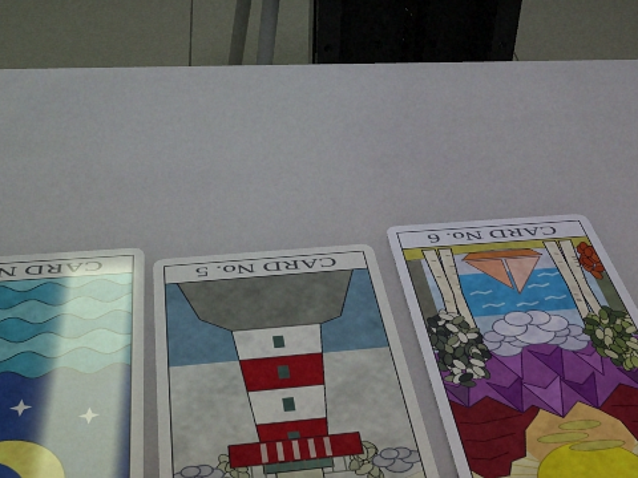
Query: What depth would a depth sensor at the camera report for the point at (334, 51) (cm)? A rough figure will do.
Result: 69 cm
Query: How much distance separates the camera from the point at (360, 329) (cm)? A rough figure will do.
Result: 25 cm
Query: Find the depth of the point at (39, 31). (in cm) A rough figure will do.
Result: 190 cm
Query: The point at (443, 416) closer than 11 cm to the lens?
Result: no
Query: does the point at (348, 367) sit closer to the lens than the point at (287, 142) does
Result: yes
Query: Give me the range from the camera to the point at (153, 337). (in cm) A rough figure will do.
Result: 25 cm
